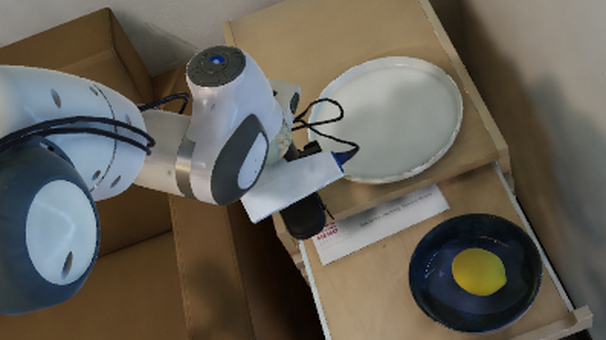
The range from the camera to the yellow lemon at (480,275) is 1.0 m.
From the viewpoint of this photo, the white leaflet at (419,208) is 1.2 m away.
From the spot at pixel (197,299) to the white leaflet at (419,208) it is 0.4 m.
A string stretched from the spot at pixel (12,63) to the yellow lemon at (480,275) would measure 1.0 m.
Between the spot at pixel (19,337) and the spot at pixel (336,295), the distance is 0.8 m.
